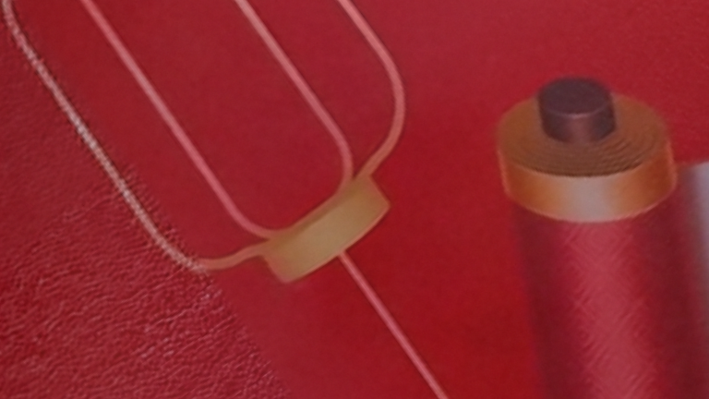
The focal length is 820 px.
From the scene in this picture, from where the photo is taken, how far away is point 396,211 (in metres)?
0.240

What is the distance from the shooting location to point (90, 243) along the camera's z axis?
254 mm

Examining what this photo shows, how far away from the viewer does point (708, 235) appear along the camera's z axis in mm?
227

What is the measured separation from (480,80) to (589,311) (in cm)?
7.3

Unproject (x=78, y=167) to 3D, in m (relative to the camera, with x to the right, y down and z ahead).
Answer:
(-0.086, -0.010, 0.255)

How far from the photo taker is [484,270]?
9.30 inches

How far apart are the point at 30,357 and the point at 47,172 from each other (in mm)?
59

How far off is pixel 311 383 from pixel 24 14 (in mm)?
146

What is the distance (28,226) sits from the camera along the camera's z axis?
258 mm

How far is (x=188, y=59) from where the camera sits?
0.250 metres

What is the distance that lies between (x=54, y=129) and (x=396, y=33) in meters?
0.111

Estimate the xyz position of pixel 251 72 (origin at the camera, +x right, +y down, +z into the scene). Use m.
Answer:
(-0.031, -0.038, 0.247)

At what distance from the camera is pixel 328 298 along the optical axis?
0.243 meters

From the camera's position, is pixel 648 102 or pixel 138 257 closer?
pixel 648 102

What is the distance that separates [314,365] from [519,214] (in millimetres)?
75

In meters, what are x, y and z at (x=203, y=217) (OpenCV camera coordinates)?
(-0.046, 0.005, 0.249)

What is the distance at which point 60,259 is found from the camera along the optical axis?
10.07 inches

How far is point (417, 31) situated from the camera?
0.240m

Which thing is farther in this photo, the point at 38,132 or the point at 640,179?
the point at 38,132

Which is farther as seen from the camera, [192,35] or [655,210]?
[192,35]

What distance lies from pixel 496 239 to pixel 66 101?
0.456 ft
